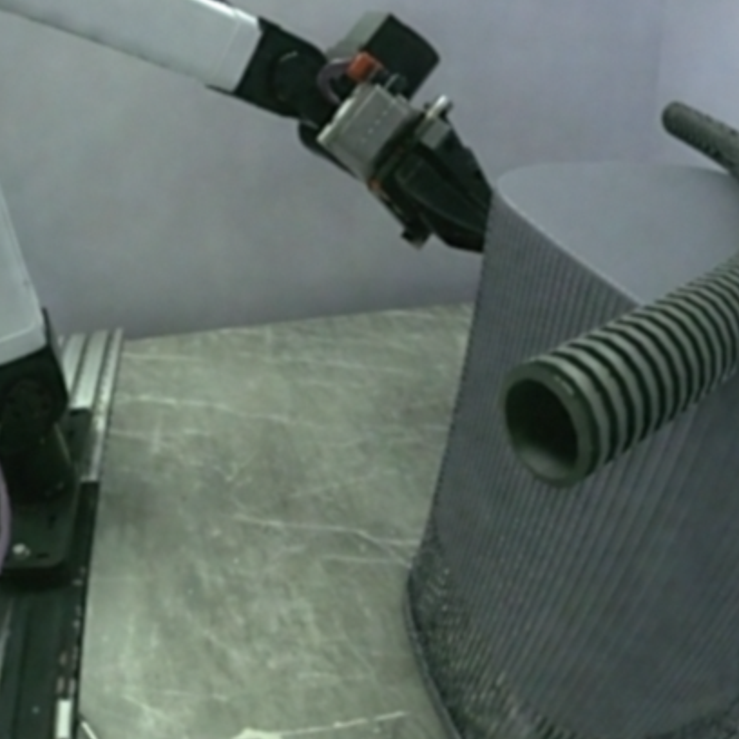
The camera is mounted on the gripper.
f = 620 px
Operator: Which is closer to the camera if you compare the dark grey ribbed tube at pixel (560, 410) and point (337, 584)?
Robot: Should be the dark grey ribbed tube at pixel (560, 410).
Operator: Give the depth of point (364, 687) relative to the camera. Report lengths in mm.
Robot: The depth is 374 mm.
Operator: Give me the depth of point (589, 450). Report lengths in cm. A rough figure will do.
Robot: It's 10 cm away.
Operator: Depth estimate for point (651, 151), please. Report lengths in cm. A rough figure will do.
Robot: 77 cm.
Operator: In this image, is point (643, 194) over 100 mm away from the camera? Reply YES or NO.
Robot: YES
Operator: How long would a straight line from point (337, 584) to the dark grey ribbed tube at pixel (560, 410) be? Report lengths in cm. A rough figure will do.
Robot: I get 35 cm.
